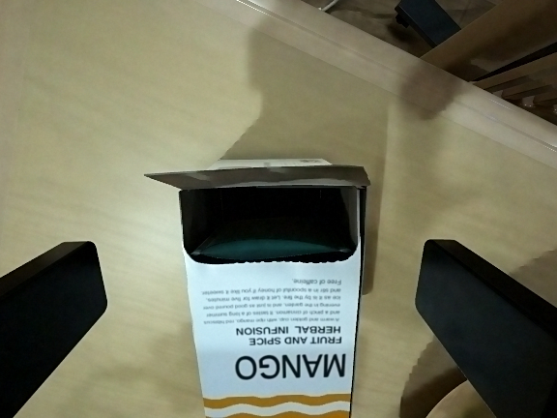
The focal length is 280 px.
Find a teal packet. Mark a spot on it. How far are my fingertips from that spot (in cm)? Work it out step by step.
Where the fingertips would meet: at (263, 252), depth ≈ 8.7 cm
Teal packet: at (249, 238), depth ≈ 11.1 cm
Forward = object depth - fingertip depth = 11.1 - 8.7 = 2.4 cm
Right of the fingertips ≈ -0.6 cm
Down from the fingertips ≈ -0.2 cm
Straight-line distance = sqrt(forward^2 + right^2 + down^2) = sqrt(2.4^2 + (-0.6)^2 + (-0.2)^2) = 2.5 cm
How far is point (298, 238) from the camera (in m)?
0.113
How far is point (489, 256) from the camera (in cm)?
20.6
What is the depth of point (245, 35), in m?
0.162
